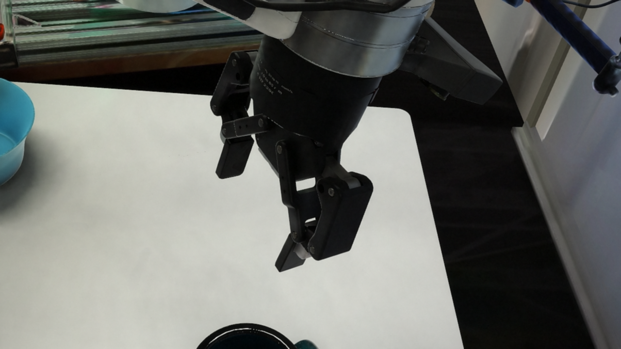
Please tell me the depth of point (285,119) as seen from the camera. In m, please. ~0.407 meters
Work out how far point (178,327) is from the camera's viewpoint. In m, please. ~0.720 meters
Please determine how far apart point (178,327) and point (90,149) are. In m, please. ~0.294 meters
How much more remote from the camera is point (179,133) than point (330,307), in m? ~0.169 meters
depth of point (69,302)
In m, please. ~0.726 meters
